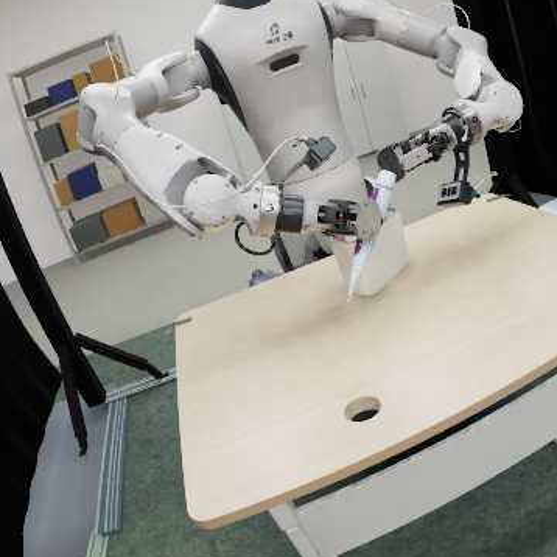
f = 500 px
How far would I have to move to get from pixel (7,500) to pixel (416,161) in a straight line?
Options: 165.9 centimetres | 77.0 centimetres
165.9 centimetres
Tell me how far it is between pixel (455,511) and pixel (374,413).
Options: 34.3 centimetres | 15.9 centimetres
34.3 centimetres
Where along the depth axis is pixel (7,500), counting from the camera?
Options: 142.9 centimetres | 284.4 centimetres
142.9 centimetres
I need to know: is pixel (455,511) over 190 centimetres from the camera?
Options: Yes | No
No
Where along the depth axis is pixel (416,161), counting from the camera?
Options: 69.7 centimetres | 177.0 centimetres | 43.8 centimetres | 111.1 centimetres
69.7 centimetres
